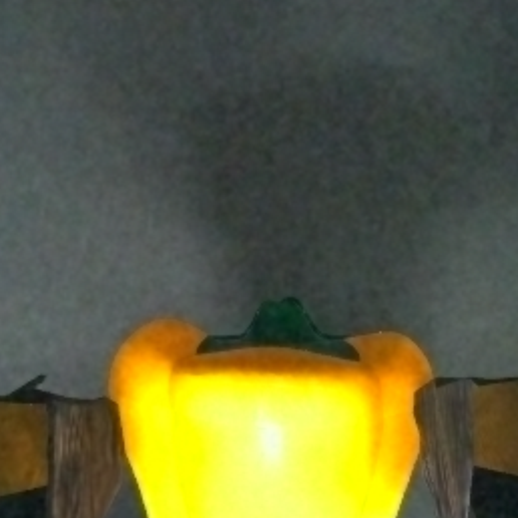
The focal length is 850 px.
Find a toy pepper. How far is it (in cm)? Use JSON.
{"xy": [231, 476], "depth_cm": 11.2}
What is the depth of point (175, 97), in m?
0.171
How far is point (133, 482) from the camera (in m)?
0.178
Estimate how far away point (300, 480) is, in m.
0.111
